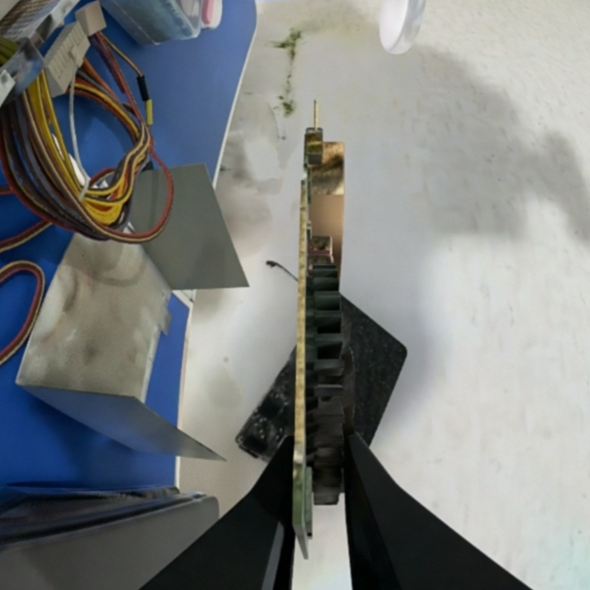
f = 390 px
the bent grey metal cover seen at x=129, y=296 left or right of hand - left
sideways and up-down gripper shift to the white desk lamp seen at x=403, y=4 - right by 82 mm, up by 226 mm
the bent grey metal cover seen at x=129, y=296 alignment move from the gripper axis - left by 140 mm, down by 19 mm
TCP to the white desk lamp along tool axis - 301 mm
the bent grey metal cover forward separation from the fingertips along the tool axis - 167 mm
